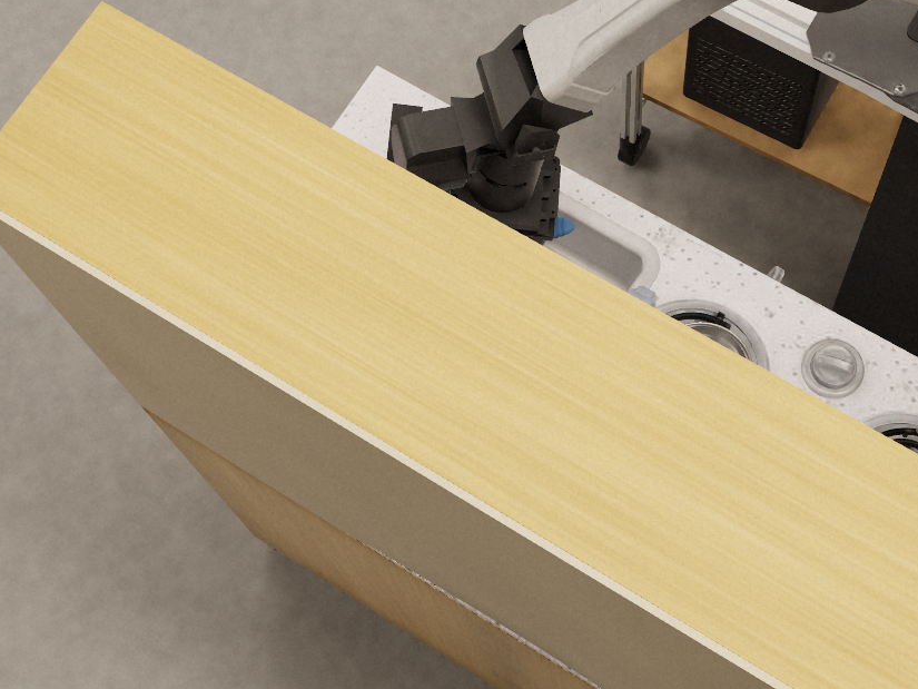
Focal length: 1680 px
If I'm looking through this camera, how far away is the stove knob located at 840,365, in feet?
4.7 feet
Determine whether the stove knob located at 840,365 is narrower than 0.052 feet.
No
